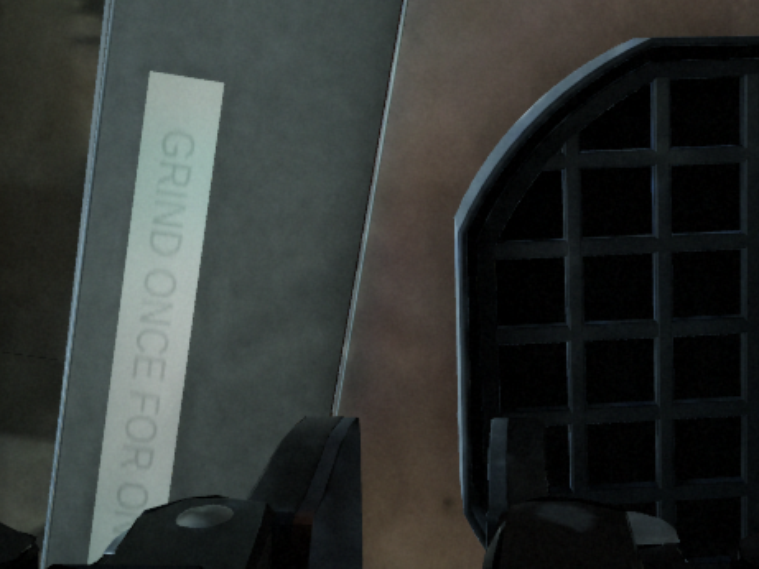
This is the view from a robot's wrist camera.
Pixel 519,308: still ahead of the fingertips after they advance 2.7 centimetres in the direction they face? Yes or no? Yes
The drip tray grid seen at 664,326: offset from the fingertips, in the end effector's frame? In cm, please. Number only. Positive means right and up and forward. (3.5, 1.5, 4.1)
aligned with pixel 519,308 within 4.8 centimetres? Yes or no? Yes
